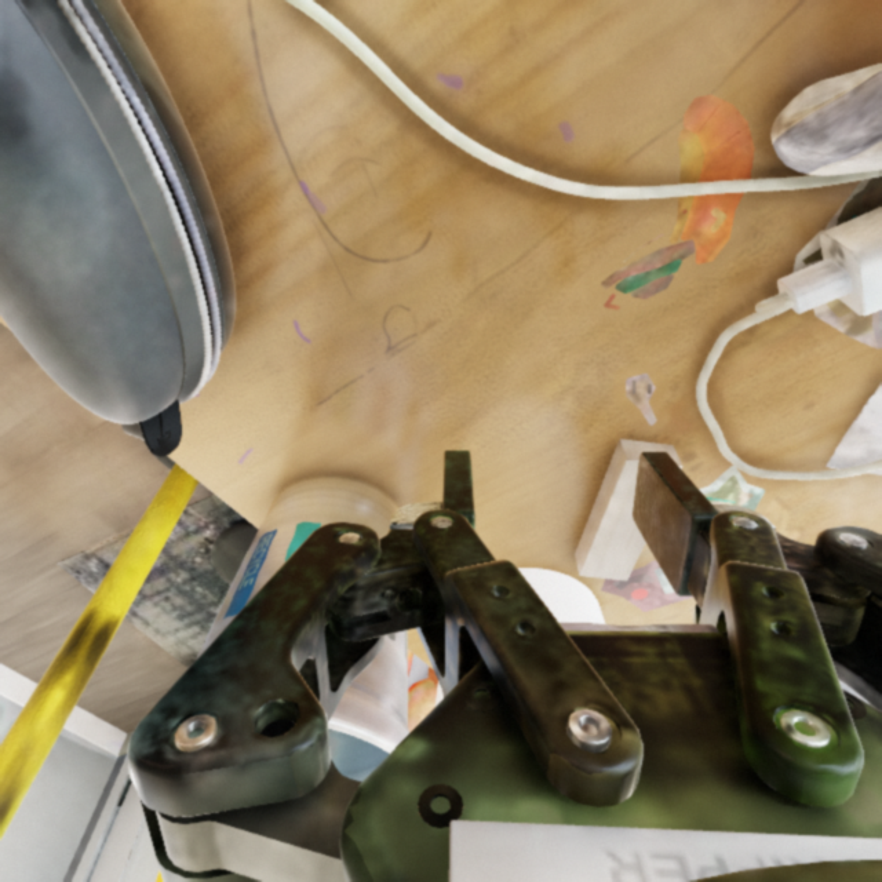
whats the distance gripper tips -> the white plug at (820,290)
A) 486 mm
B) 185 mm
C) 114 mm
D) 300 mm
C
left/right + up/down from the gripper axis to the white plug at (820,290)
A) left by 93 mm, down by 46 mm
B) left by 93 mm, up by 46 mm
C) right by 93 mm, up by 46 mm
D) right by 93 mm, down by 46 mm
C
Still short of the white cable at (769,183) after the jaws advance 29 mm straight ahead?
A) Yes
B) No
A
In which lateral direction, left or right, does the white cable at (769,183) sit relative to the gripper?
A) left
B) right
B
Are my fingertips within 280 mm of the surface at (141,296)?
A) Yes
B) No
A
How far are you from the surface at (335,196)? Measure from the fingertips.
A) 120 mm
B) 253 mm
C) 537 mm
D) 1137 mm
A
